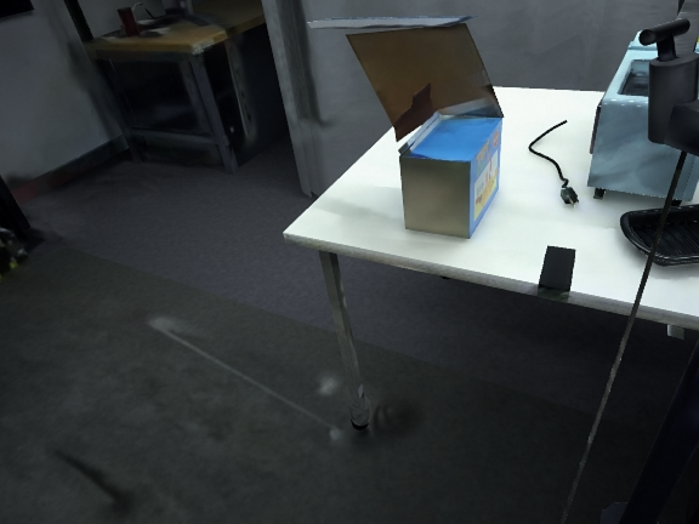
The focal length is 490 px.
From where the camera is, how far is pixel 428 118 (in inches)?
37.36

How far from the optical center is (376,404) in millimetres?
1574

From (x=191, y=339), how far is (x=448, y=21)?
5.009 ft

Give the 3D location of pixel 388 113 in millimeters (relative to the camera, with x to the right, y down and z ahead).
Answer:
(88, -326, 1062)

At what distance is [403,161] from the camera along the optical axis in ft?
2.854

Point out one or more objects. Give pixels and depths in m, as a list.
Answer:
- blue cardboard toy box [437, 188]: 0.871 m

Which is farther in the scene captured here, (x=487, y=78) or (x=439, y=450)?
(x=439, y=450)

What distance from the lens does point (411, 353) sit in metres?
1.720

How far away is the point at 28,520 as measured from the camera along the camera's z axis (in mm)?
1442

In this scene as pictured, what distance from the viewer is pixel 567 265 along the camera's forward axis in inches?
31.88

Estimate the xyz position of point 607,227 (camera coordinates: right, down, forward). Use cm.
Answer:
(47.9, -6.4, 87.6)

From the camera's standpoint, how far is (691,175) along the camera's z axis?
83.3cm

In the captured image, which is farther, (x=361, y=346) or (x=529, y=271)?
(x=361, y=346)

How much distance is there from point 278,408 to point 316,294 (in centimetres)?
56.3

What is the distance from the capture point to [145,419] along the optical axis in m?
1.669

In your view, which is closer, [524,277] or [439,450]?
[524,277]

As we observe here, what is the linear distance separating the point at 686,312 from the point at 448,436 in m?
0.901

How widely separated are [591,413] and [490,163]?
0.939 metres
